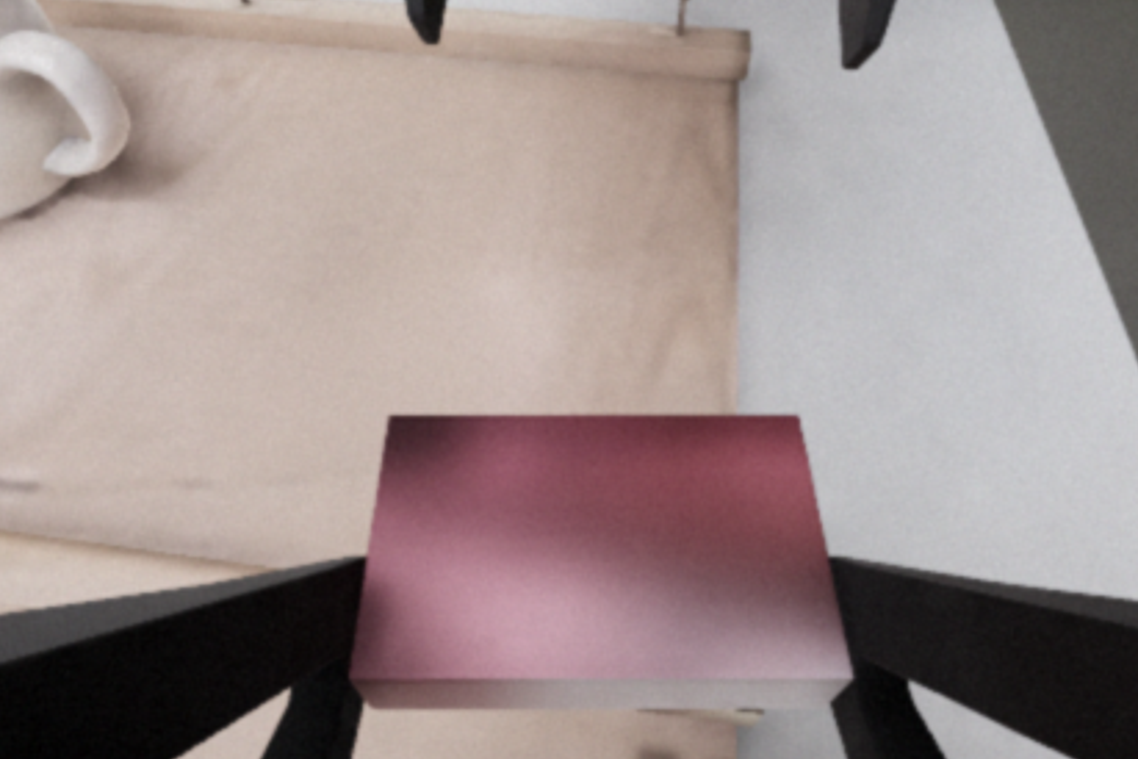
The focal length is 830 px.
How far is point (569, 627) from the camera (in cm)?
9.8
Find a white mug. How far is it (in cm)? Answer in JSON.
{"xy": [15, 106], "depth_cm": 29.8}
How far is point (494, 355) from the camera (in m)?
0.287
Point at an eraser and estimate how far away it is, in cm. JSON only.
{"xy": [635, 574], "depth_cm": 10.2}
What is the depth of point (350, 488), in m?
0.256
